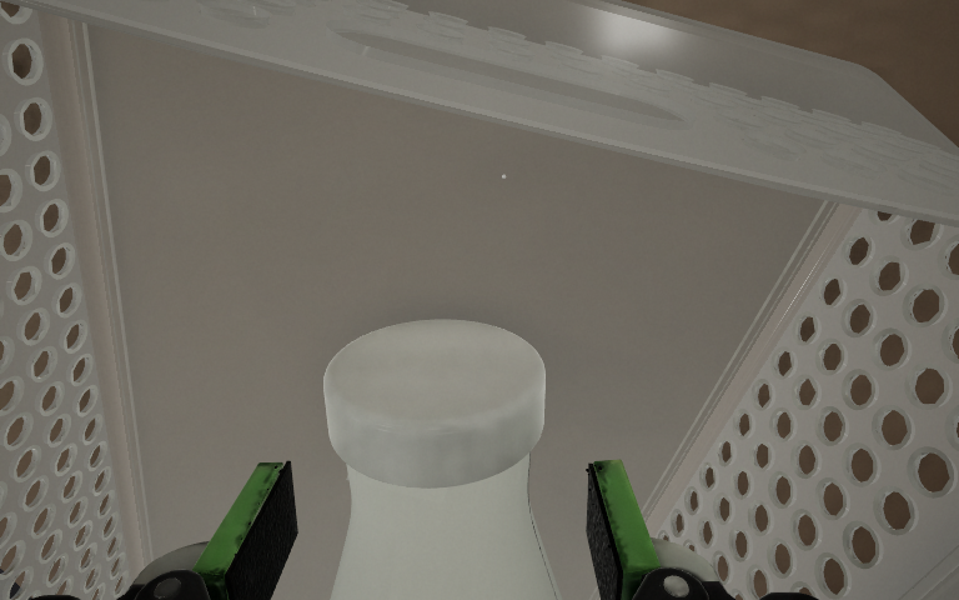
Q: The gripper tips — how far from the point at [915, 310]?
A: 14.3 centimetres
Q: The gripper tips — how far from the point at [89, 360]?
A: 10.7 centimetres
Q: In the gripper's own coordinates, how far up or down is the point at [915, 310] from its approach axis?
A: up: 4.2 centimetres
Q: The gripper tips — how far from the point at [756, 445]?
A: 9.1 centimetres
